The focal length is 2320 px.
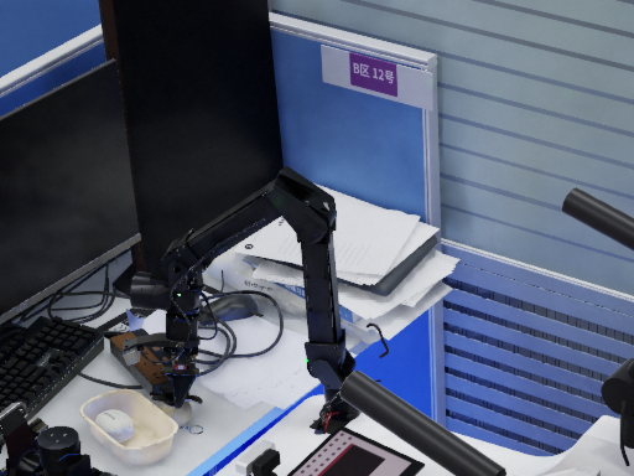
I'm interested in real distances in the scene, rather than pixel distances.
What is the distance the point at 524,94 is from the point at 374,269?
41.3 cm

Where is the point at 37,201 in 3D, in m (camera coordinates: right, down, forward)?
(-0.486, -0.064, 4.037)

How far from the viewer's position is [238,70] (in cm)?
432.2

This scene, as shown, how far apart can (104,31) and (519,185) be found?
0.797m

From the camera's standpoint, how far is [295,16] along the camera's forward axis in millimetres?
4361

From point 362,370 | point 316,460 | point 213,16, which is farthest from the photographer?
point 362,370

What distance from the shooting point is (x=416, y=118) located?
4.217 meters

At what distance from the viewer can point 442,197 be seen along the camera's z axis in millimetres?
4330

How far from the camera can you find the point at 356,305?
163.68 inches

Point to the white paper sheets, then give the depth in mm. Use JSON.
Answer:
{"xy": [409, 246], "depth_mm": 4247}

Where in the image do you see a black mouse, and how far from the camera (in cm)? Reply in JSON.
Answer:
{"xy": [234, 309], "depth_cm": 424.5}

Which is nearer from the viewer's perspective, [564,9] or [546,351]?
[564,9]

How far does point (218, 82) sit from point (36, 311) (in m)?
0.544

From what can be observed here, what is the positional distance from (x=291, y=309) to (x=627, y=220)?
102.0cm

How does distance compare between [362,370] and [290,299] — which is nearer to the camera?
[290,299]

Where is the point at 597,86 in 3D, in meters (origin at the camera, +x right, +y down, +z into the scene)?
(0.484, -0.262, 4.003)

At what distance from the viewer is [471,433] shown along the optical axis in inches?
178.26

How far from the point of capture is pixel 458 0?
4109mm

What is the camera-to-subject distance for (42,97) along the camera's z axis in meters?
3.989
